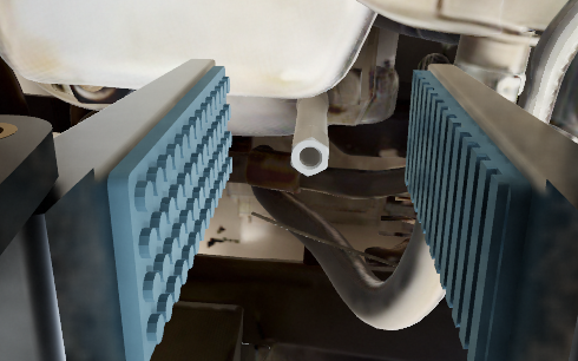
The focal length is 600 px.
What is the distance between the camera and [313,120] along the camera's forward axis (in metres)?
0.21

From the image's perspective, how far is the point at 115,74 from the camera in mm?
197

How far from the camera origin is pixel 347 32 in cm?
19.1

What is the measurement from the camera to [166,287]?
7.3 cm

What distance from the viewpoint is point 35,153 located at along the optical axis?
0.04 meters

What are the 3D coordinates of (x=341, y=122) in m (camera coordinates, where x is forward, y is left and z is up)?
(0.288, -0.025, 0.028)

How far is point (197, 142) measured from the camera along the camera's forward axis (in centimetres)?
8.9

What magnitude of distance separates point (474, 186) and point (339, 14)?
0.13 metres

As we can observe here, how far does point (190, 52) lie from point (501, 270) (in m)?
0.15

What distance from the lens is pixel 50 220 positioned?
45 mm

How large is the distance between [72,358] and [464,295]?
0.137 feet

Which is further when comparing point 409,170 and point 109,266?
point 409,170

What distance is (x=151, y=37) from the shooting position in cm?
18.8

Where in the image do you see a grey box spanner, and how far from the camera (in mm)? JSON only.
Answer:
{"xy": [317, 143], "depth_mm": 187}

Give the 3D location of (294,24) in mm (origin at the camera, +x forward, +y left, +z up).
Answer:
(186, -2, 48)

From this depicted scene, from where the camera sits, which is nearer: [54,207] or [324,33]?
[54,207]
